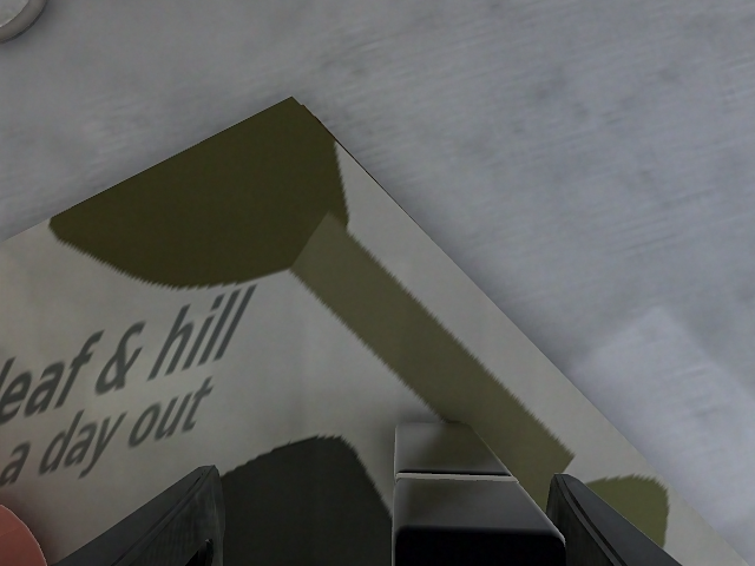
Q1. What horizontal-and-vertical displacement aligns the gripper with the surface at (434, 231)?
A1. Slide 1.5cm right and 2.2cm up.

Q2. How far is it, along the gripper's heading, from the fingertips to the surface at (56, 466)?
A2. It's 3.6cm.

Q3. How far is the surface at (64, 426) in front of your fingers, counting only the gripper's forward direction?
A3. Estimated 4.2cm.

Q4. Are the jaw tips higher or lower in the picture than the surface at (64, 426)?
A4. The jaw tips are lower in the picture.

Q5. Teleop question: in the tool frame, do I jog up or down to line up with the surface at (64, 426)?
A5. You'd move down.

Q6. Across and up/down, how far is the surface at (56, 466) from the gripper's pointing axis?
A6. Go 8.9cm left and 2.8cm down.

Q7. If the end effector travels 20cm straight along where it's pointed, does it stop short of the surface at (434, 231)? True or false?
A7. false

